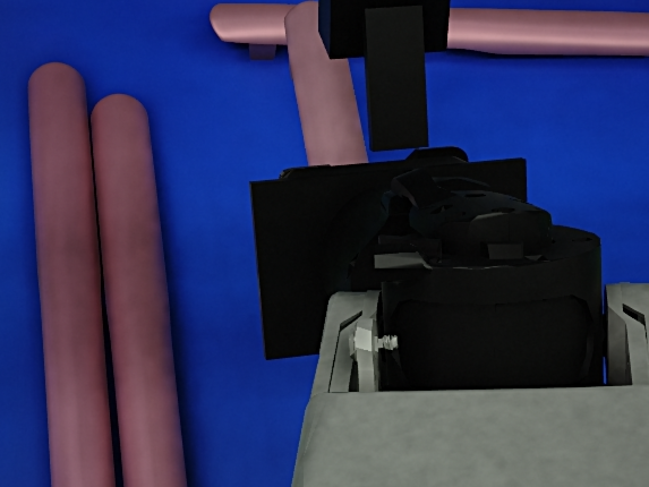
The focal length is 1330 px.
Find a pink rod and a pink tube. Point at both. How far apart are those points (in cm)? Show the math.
Pink rod: at (497, 40), depth ≈ 70.6 cm
Pink tube: at (69, 142), depth ≈ 64.6 cm
Difference across the image ≈ 22.3 cm
Depth difference = 70.6 − 64.6 = 6.0 cm
Distance = √(difference across the image² + depth difference²) = √(22.3² + 6.0²) = 23.1 cm
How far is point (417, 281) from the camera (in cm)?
34.8
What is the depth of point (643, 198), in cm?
68.4
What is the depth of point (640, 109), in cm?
71.2
